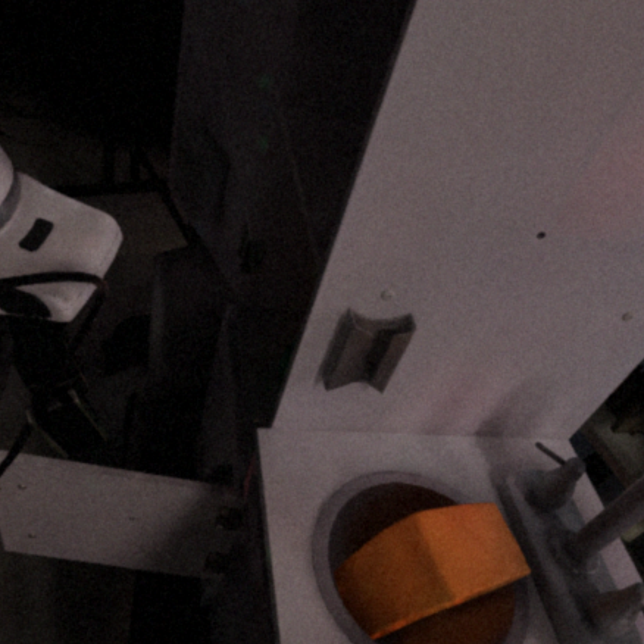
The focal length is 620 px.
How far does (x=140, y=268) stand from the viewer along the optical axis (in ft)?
6.294

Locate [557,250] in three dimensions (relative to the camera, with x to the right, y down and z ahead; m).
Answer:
(0.154, -0.046, 0.424)

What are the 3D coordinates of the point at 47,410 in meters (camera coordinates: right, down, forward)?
(-0.169, 0.055, 0.370)

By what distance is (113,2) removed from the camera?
1688 millimetres

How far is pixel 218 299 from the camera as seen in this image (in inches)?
33.61

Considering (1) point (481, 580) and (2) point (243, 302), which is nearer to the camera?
(1) point (481, 580)

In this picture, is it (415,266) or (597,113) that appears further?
(415,266)

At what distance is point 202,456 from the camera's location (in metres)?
0.847

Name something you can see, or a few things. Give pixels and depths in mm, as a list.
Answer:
- orange yellow toy (475, 535): 426 mm
- cabinet door (90, 528): 604 mm
- tap spout (627, 503): 421 mm
- tap knob (552, 484): 490 mm

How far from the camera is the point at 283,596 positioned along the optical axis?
406 mm

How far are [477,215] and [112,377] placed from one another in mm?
569

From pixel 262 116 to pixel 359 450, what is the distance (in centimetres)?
34.2

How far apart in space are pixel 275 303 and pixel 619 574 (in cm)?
44.5

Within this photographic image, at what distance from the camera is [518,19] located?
315mm

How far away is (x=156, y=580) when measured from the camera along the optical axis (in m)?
0.804

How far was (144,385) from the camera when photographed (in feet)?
2.708

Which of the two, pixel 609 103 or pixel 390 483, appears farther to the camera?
pixel 390 483

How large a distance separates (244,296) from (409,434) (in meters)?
0.282
